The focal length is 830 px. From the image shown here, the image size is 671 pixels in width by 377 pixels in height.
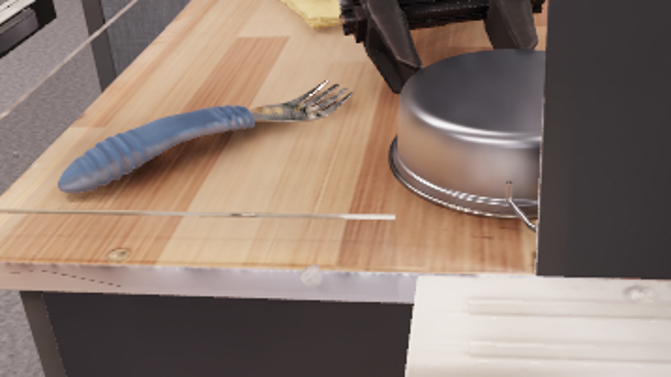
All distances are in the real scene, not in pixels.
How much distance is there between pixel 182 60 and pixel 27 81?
180.5cm

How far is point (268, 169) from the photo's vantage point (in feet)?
1.099

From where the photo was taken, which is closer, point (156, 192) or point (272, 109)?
point (156, 192)

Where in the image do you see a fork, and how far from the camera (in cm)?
(158, 132), 33.5 cm

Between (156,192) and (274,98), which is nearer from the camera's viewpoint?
(156,192)

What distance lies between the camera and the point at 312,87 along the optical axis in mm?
405

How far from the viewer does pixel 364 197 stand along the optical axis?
1.018ft

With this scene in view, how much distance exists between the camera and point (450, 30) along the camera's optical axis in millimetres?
462

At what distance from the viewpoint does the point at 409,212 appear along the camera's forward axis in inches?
11.76

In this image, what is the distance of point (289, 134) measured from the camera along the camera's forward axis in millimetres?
362

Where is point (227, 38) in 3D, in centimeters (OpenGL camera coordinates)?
(-6.1, 8.6, -47.6)

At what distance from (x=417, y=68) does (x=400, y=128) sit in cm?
5.4

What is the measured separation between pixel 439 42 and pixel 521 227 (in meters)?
0.187

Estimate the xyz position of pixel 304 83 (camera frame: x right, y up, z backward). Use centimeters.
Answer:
(-1.5, 5.2, -41.0)

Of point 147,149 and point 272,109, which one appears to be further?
point 272,109

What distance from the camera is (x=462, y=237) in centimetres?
28.3

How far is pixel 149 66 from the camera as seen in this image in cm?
44.6

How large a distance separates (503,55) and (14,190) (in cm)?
20.5
